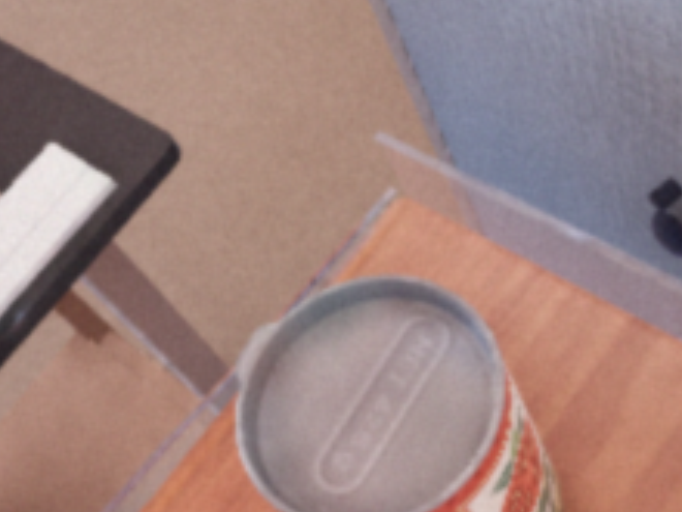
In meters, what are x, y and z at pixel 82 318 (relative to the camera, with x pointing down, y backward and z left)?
(0.059, -1.102, 0.246)

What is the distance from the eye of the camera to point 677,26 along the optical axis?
426mm

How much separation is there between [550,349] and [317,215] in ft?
3.260

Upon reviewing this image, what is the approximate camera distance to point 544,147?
0.651 m

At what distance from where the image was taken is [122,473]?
3.385 ft

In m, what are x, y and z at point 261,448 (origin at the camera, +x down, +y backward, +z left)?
(0.047, -0.282, 0.019)

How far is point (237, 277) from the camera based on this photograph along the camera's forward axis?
4.371 feet

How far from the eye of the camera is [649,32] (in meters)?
0.448

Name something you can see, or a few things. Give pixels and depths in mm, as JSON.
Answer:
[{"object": "tomato sauce can", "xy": [410, 476], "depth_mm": 266}]

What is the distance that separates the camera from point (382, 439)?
0.273 meters

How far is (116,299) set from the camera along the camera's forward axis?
0.634 meters

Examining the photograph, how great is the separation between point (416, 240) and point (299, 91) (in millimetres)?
1083

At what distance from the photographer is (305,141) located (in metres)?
1.407
